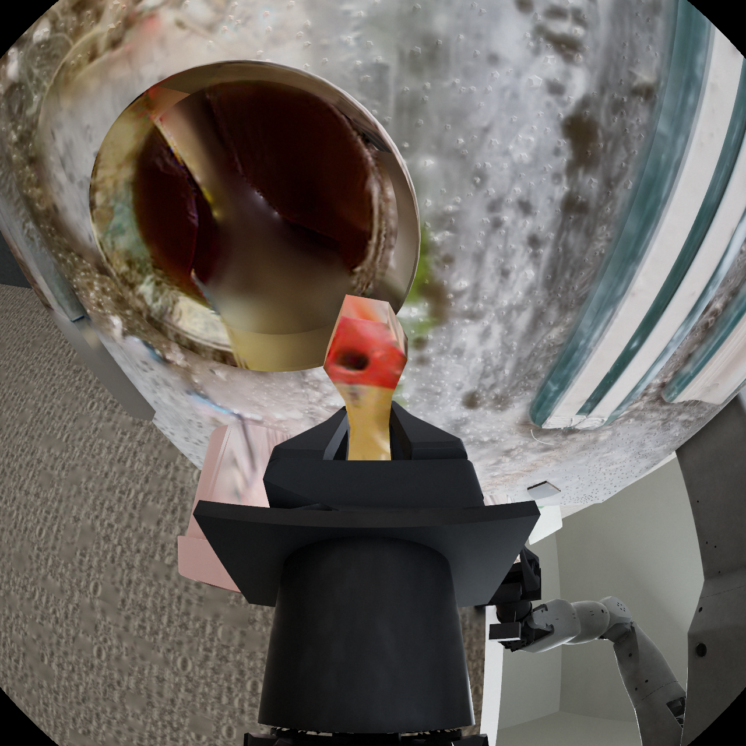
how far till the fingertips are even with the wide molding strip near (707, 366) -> 0.048 meters
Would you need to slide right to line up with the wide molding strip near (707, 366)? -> yes
